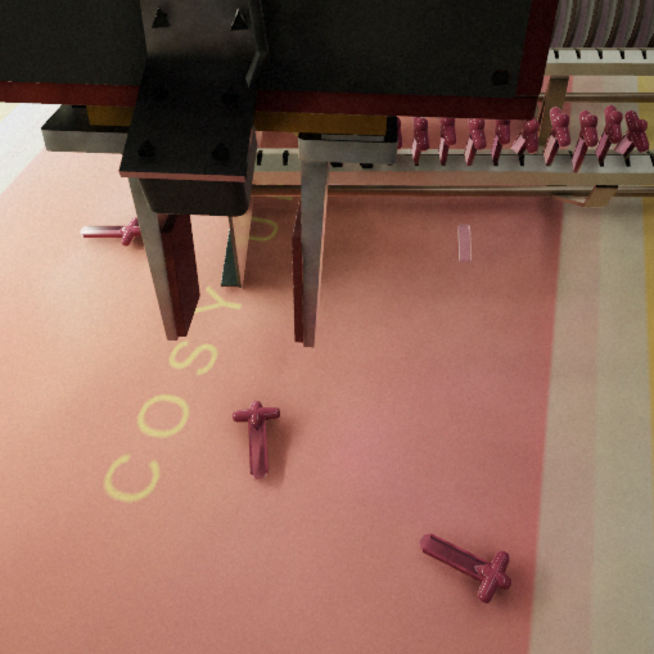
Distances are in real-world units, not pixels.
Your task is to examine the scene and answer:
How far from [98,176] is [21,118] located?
0.264 ft

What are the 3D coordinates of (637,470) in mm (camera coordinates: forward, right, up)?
(257, 112, -52)

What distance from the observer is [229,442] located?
268 mm

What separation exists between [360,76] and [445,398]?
0.147 metres

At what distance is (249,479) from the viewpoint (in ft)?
0.845

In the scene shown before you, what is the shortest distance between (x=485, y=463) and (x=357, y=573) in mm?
62

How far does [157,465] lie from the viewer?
0.262 m

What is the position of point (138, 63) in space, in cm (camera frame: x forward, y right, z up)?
(16.8, -4.5, 6.3)

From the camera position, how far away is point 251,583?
0.233 meters

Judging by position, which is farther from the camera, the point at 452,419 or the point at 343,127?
the point at 452,419

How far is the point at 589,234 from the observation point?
0.339 metres

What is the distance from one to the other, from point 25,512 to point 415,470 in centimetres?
13.9

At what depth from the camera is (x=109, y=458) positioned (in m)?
0.264

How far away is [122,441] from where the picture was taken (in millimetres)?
269

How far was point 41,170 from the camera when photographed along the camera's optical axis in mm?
379

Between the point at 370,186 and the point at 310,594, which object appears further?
the point at 370,186

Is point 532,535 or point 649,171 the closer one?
point 532,535
